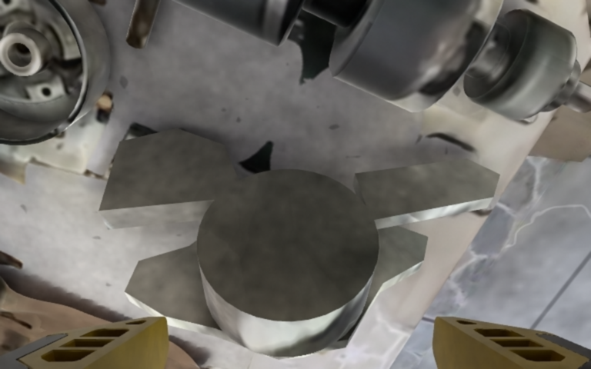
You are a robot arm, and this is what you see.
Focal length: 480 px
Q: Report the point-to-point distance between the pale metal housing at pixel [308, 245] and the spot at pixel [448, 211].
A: 6.4 centimeters
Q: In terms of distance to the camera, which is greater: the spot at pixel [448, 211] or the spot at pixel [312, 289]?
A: The spot at pixel [448, 211]
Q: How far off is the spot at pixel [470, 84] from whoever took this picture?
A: 19.2 centimeters
